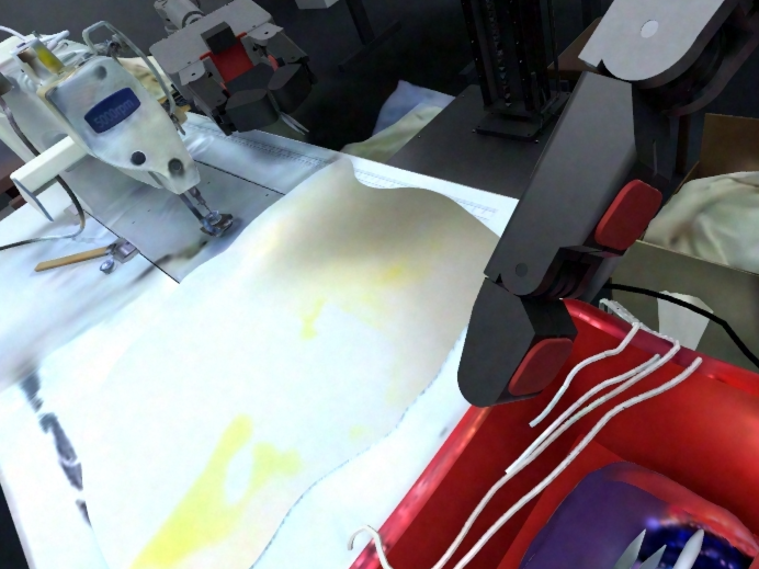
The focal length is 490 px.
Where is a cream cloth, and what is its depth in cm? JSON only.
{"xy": [217, 423], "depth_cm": 41.8}
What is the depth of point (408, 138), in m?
1.526
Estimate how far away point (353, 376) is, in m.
0.407
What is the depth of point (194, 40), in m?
0.733
